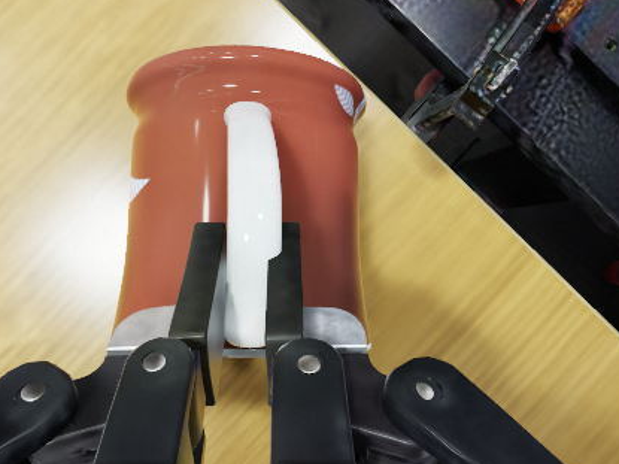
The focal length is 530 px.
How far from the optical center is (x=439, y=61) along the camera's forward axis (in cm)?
26.7

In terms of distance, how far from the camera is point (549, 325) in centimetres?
26.8

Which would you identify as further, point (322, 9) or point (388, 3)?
point (322, 9)

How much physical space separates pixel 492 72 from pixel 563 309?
124mm

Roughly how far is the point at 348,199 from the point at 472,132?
975 millimetres

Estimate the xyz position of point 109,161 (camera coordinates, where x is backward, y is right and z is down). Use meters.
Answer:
(-0.244, -0.094, -0.033)

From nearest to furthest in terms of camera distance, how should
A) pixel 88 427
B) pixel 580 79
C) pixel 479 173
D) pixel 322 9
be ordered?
pixel 88 427 → pixel 580 79 → pixel 479 173 → pixel 322 9

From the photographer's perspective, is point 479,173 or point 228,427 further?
point 479,173

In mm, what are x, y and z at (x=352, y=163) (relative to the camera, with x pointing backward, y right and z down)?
(-184, 15, -24)

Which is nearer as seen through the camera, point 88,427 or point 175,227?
point 88,427

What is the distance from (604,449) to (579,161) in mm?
142

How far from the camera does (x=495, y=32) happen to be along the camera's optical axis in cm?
26.2

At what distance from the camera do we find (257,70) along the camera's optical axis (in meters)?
0.16

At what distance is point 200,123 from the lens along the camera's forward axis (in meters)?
0.16

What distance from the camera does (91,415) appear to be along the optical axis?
0.09 m

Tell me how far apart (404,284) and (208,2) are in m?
0.17

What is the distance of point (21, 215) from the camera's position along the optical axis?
0.786ft

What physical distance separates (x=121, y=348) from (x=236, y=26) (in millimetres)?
198

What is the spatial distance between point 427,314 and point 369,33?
910 mm

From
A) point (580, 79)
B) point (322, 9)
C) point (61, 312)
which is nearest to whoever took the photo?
point (61, 312)

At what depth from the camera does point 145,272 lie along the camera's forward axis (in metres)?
0.16

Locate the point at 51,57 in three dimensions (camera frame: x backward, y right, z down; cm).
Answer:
(-24.2, -12.2, -8.2)

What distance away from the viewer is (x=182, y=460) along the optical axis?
0.261 feet
